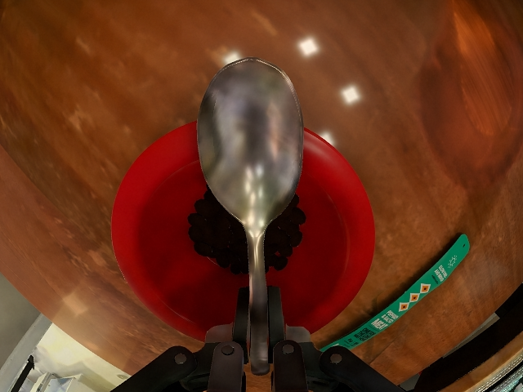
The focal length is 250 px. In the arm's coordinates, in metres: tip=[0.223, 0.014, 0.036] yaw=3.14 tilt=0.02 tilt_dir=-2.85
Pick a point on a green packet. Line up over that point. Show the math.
Green packet: at (427, 282)
Spot straight below the gripper: (258, 253)
Error right in the image ≈ 0.156 m
Error up in the image ≈ -0.043 m
Image right, in the arm's axes = (cos(yaw), sin(yaw)) = (cos(3.14), sin(3.14)) = (-1.000, 0.002)
Image up, in the arm's axes = (-sin(yaw), cos(yaw)) = (-0.002, -1.000)
Move = error right × image right + error up × image up = 0.156 × (-1.000, 0.002) + (-0.043) × (-0.002, -1.000) = (-0.156, 0.043) m
Goal = tip + move = (0.223, 0.014) + (-0.156, 0.043) = (0.067, 0.057) m
Distance to move = √((-0.156)² + 0.043²) = 0.162 m
Lined up already (within 0.02 m)? 0.162 ≥ 0.02, so no
